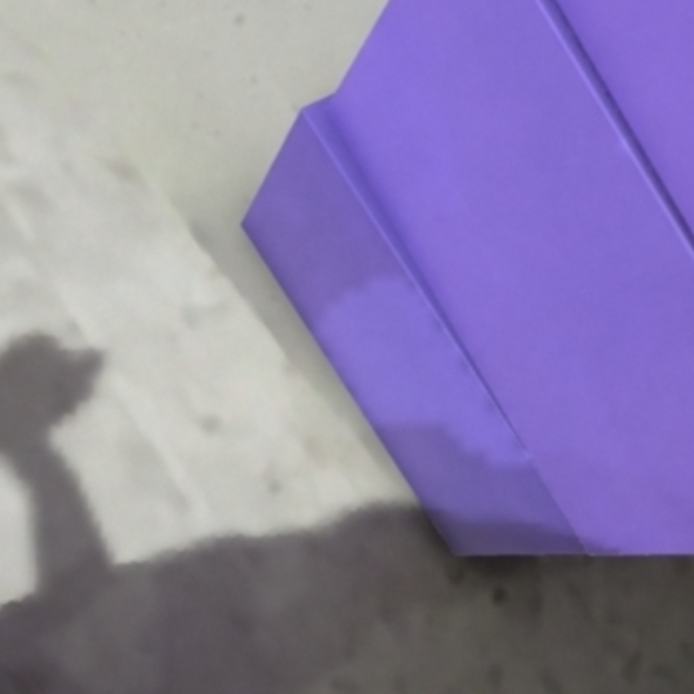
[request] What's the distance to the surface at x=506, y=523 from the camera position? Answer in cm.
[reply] Estimated at 22.2 cm.
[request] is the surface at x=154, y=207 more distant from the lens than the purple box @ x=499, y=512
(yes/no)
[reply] yes
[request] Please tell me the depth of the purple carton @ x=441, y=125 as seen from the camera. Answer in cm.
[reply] 16.4 cm.
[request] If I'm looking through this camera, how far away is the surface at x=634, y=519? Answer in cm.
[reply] About 17.3 cm from the camera.
